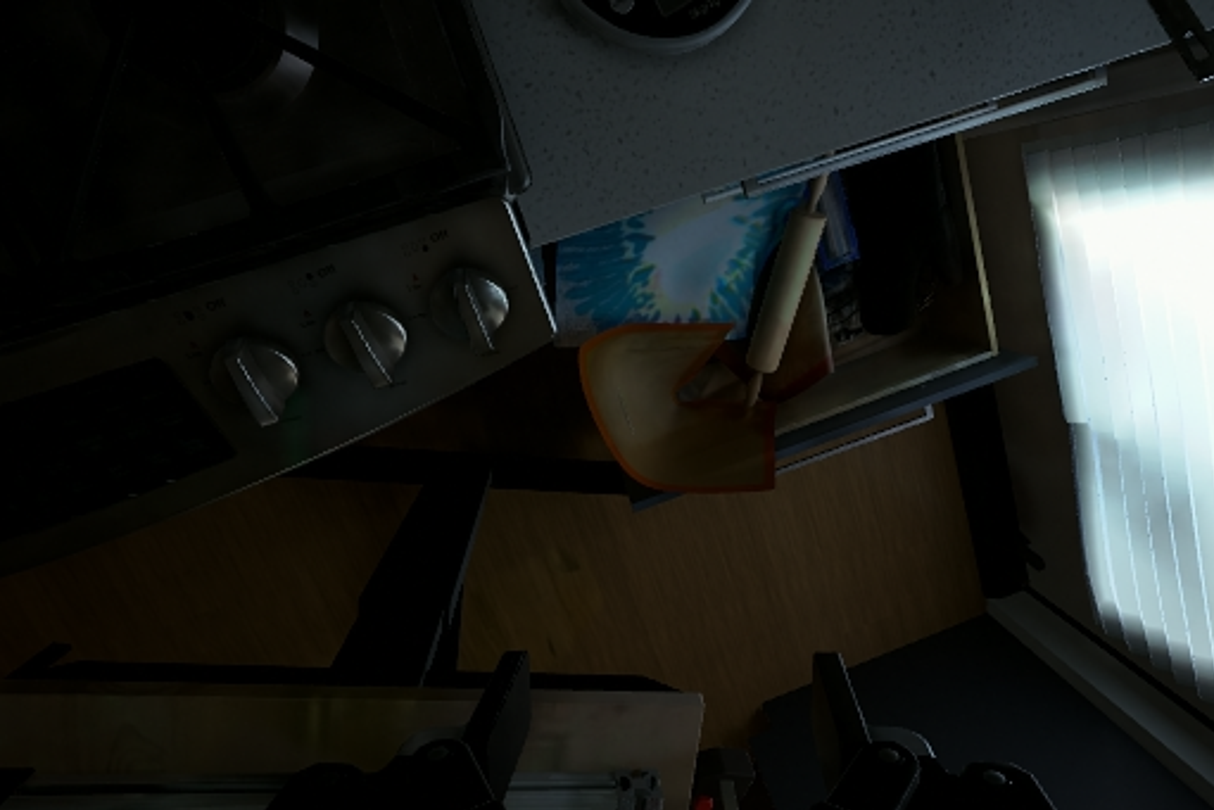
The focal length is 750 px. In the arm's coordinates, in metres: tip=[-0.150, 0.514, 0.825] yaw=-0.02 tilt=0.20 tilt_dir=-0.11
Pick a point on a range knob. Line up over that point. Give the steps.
Range knob: pixel (485, 305)
Spot straight below the gripper: (567, 309)
Offset right in the picture ≈ -0.067 m
Offset up in the picture ≈ 0.063 m
Picture right, in the arm's axes = (cos(yaw), sin(yaw)) = (cos(-0.02), sin(-0.02)) = (1.000, -0.020)
Picture up, in the arm's axes = (-sin(yaw), cos(yaw)) = (0.020, 1.000)
Move = offset right × picture right + offset up × picture up = -0.067 × (1.000, -0.020) + 0.063 × (0.020, 1.000) = (-0.066, 0.064) m
Goal = tip + move = (-0.150, 0.514) + (-0.066, 0.064) = (-0.216, 0.578) m
Distance to move = √((-0.066)² + 0.064²) = 0.092 m
Lined up to begin with (within 0.02 m)? 0.092 ≥ 0.02, so no
